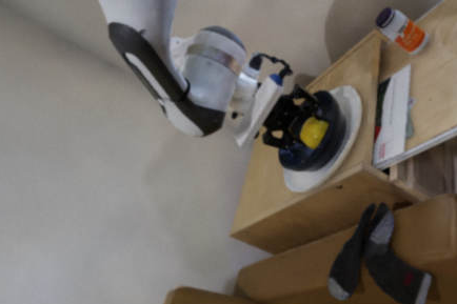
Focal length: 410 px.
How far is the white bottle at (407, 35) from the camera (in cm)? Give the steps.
True span ≈ 9.6 cm
Opposite edges: (387, 19), (423, 48)
Span in the image = √((423 - 387)² + (48 - 19)²) = 46 px
Depth = focal length · true span / span in the image = 410 · 9.6 / 46 = 85.6 cm
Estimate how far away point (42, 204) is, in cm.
111.9
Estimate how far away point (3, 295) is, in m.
0.998
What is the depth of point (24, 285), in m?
1.028
